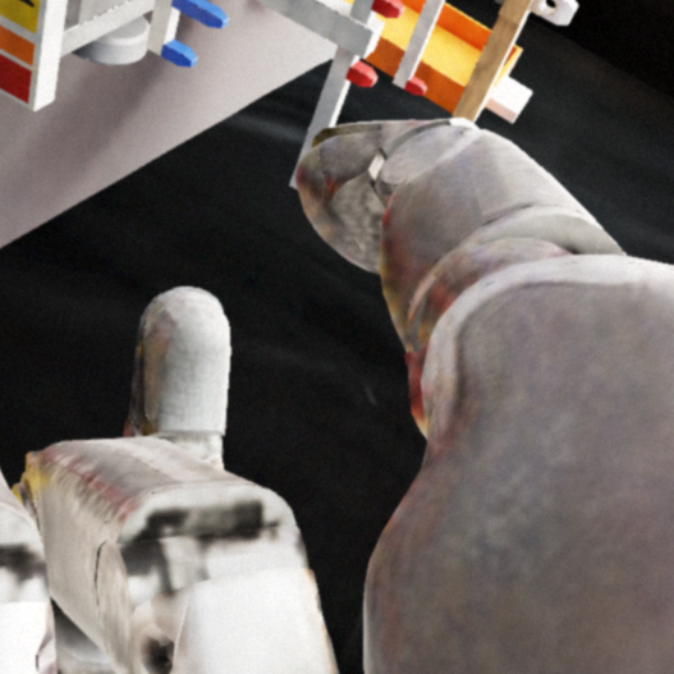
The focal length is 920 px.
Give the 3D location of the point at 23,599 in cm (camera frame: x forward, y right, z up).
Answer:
(5.9, -2.0, -1.6)

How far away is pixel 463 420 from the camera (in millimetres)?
65

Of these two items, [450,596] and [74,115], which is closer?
[450,596]

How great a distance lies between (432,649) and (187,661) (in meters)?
0.020

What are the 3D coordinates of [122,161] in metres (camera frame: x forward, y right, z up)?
(0.613, -0.140, 0.115)

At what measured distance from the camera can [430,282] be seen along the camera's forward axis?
0.085 m

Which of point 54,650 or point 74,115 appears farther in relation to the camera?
point 74,115

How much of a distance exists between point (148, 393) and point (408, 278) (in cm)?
7.1

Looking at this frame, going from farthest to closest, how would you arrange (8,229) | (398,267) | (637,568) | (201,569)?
(8,229), (398,267), (201,569), (637,568)

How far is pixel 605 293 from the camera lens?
67 millimetres

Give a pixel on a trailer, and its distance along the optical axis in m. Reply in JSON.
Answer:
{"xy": [399, 23], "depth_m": 0.584}

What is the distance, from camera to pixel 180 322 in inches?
5.71

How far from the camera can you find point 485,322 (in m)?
0.073

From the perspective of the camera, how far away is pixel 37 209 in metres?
0.538

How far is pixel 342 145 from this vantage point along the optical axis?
0.396 ft

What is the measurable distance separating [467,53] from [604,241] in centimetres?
54.3

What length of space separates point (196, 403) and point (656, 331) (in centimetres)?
9.9

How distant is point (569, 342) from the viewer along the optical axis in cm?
6.4
